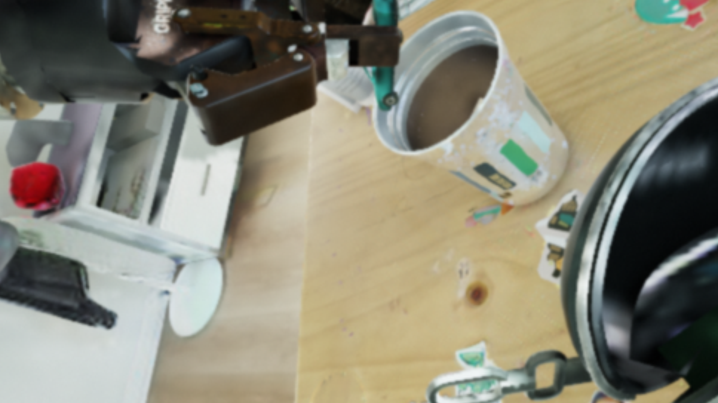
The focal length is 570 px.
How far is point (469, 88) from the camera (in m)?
0.414
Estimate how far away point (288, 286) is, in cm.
211.3
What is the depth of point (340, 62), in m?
0.283
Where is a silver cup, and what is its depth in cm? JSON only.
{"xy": [516, 165], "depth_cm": 38.2}
